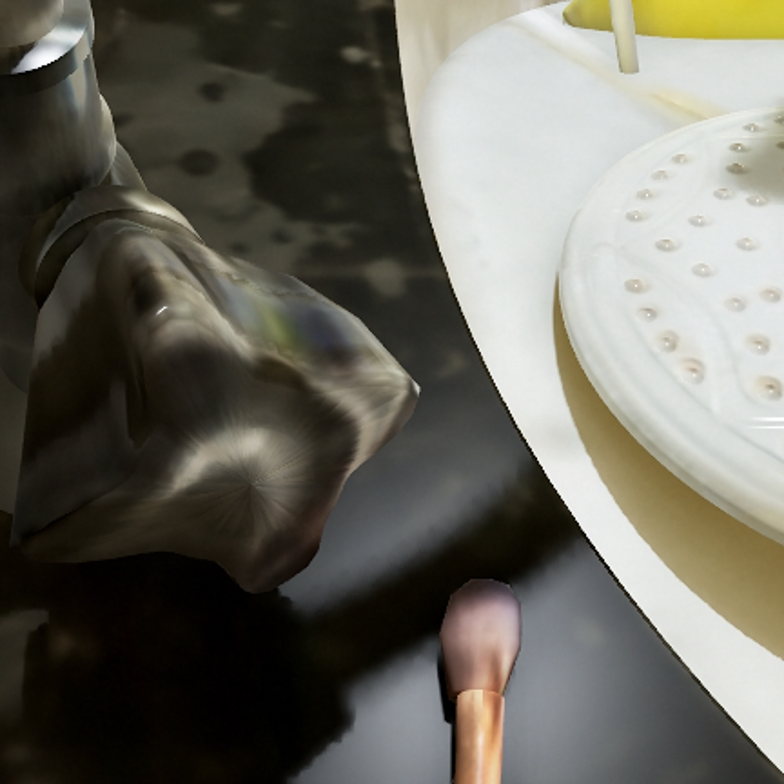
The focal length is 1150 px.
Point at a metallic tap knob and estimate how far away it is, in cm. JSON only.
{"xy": [149, 371], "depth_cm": 10.9}
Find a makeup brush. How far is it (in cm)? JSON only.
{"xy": [481, 685], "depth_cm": 16.2}
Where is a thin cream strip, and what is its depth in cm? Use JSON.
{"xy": [621, 31], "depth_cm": 36.4}
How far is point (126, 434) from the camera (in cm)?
11.4
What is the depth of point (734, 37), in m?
0.387
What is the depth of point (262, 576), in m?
0.137
